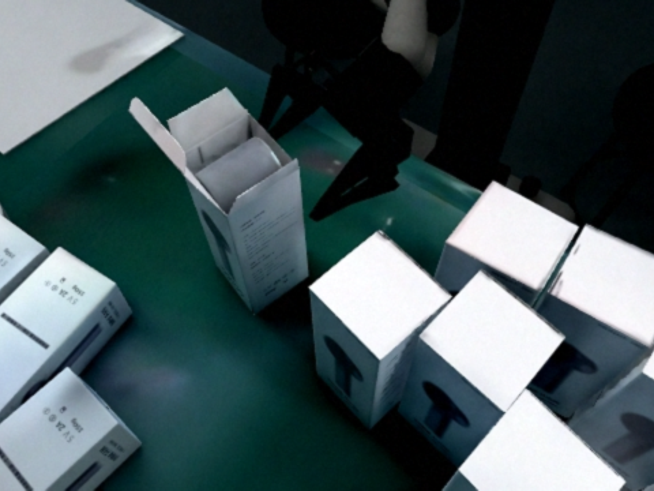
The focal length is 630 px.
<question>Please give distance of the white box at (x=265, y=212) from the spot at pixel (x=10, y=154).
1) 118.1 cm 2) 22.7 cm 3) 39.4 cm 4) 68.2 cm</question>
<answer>3</answer>
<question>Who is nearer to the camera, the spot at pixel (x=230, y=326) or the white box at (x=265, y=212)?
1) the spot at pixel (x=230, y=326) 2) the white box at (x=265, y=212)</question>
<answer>2</answer>
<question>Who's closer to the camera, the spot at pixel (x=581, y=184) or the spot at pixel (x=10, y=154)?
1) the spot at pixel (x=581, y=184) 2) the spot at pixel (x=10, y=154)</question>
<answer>2</answer>
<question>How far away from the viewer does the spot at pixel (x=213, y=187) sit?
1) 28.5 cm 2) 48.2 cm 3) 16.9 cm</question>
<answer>2</answer>
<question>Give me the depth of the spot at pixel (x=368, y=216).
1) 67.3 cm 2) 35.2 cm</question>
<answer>1</answer>
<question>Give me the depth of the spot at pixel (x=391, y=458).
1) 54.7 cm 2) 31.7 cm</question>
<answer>1</answer>
